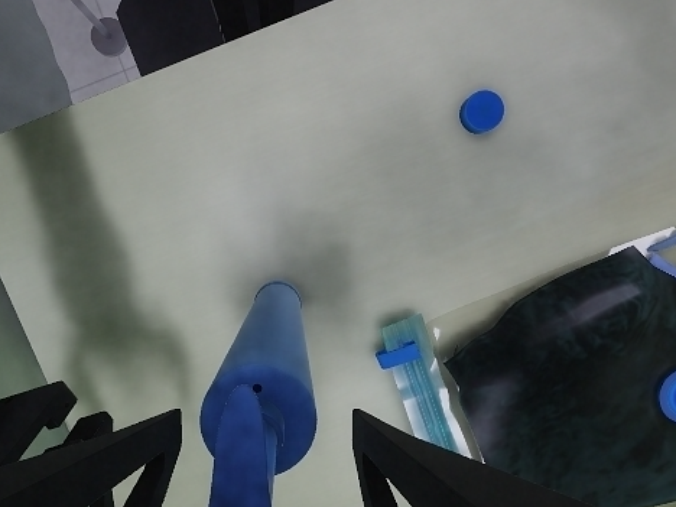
What's the range from the camera to the blue hand air pump at pixel [269, 397]? Answer in cm. Answer: 9.5 cm
Please estimate how far the blue valve cap at pixel [487, 106] lies from the blue hand air pump at pixel [269, 397]. Answer in cm. Answer: 30.7 cm
Is the blue valve cap at pixel [487, 106] less than 20 cm out from the lens? Answer: nope
How far is the spot at [149, 321] away from the spot at [330, 140]? Answer in cm. Answer: 24.6 cm
Range to the spot at [149, 321]? Answer in cm. Answer: 25.4 cm
What's the camera depth reading for the spot at [263, 184]? Answer in cm. Answer: 26.6 cm
What distance is there between the spot at [29, 139] and the spot at [338, 120]? Answer in cm. Answer: 29.1 cm
